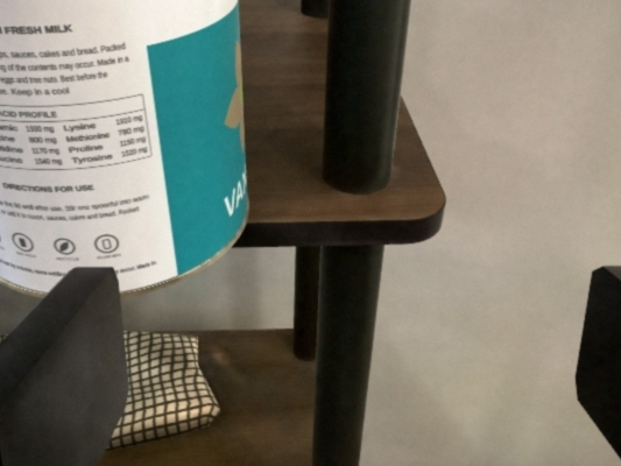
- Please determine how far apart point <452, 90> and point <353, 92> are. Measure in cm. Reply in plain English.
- distance from point <452, 90> to point <353, 92> is roughly 43.7 cm
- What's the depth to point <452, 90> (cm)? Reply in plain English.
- The z-distance from the camera to point <452, 90> is 63.5 cm.
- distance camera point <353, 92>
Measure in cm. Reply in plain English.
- Measured from the camera, point <353, 92> is 22.8 cm away.
